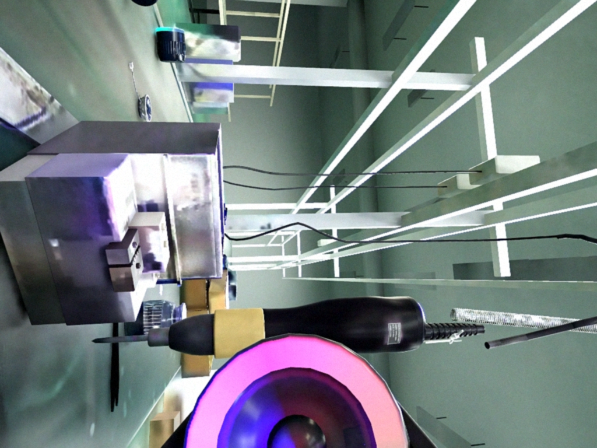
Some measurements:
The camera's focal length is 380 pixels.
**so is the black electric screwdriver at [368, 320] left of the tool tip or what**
no

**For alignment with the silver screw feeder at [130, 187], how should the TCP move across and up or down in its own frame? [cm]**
left: 13.0 centimeters / up: 1.5 centimeters

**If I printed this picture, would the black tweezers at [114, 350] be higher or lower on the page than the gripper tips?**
higher

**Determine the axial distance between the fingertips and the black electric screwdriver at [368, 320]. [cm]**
13.8 centimeters

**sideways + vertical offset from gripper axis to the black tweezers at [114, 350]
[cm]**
left: 23.3 centimeters / down: 23.3 centimeters

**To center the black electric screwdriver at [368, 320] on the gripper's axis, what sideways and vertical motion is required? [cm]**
right: 5.1 centimeters / down: 6.6 centimeters

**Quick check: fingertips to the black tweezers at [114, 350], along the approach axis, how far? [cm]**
29.6 centimeters

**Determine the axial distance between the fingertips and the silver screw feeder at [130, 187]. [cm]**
19.8 centimeters

